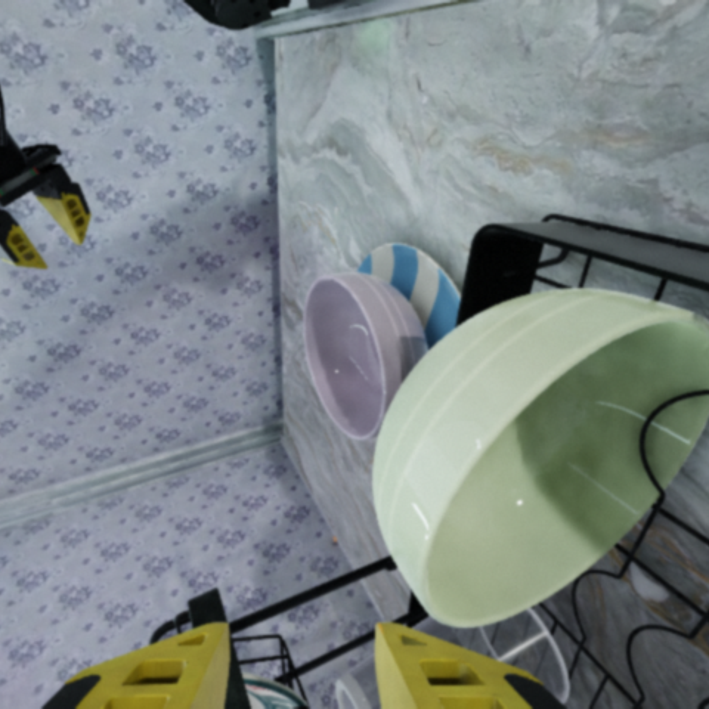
Depth aside, aligning with the light green bowl located at (538, 403) needs a move of 13.0 centimeters to the right and 2.5 centimeters up.
To aim the arm at the black dish rack located at (511, 251), jog it 11.5 centimeters to the right and 10.7 centimeters up.
To line the gripper up with the spot at pixel (488, 337), it should move 6.4 centimeters to the right and 7.2 centimeters up.
With respect to the fingers, the spot at pixel (514, 593) is located on the right.
The gripper's remaining advance to be level with the black dish rack located at (511, 251) is 14.4 centimeters.
In the gripper's forward direction, the gap from the tips to the light green bowl located at (538, 403) measures 13.2 centimeters.
